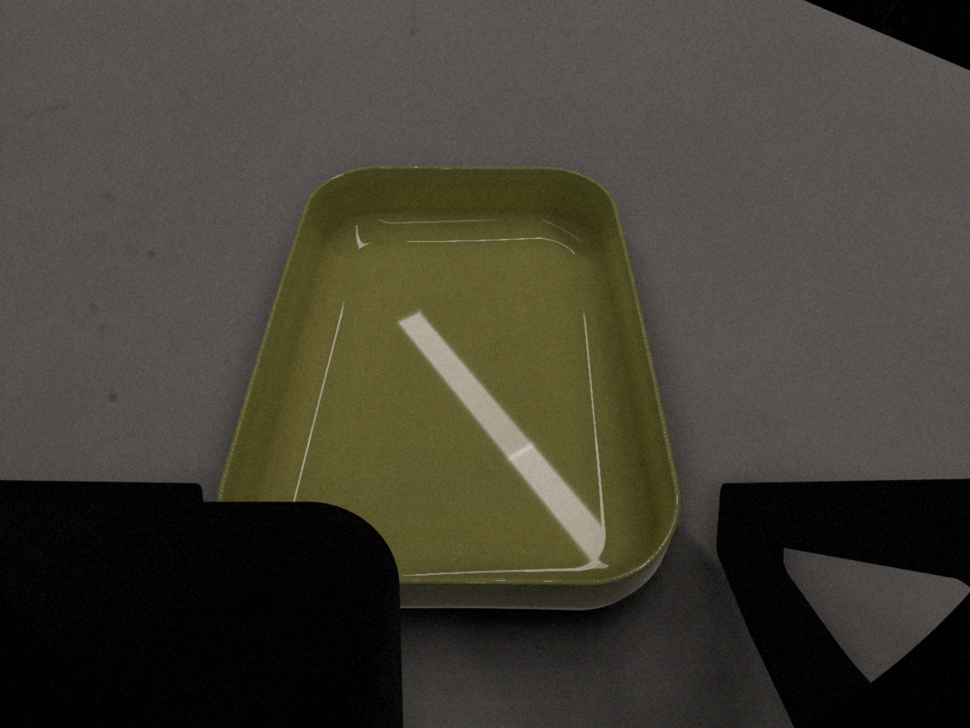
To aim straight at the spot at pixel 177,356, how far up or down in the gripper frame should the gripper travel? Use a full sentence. In the wrist camera image, the vertical offset of the spot at pixel 177,356 from the gripper's pointing line is 1.0 inches up.
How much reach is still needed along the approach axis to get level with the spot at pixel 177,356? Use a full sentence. Depth-wise, along the approach, the spot at pixel 177,356 lies in front of the fingers by 1.7 inches.
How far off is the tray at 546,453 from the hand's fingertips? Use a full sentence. The gap between the jaw tips and the tray at 546,453 is about 1.1 inches.
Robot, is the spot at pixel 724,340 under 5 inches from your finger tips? Yep
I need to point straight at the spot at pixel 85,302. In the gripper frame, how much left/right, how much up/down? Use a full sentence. The sideways and vertical offset from the gripper's axis to the spot at pixel 85,302 is 4.2 inches left and 1.5 inches up.
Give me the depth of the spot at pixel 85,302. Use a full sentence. Along the camera's viewing axis, the spot at pixel 85,302 is 6.8 inches out.
